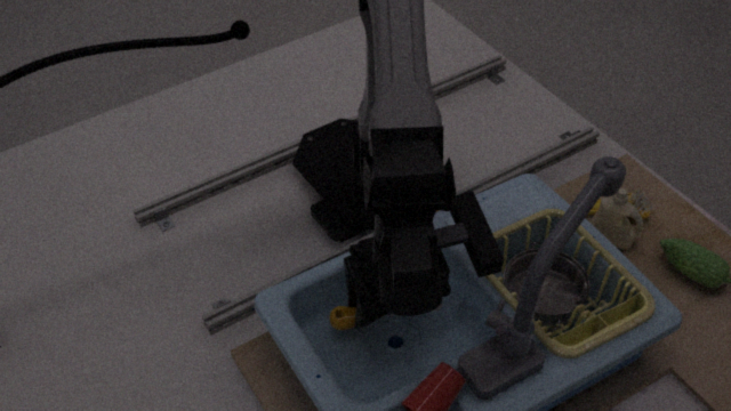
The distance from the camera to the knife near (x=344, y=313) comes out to 100 centimetres.
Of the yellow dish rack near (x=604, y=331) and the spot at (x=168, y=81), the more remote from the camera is the spot at (x=168, y=81).
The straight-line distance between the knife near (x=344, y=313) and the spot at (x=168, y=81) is 177 centimetres.
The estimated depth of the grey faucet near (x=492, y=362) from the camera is 90 centimetres.
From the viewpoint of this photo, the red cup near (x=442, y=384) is 87 centimetres away.
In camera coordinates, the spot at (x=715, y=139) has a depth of 241 centimetres.
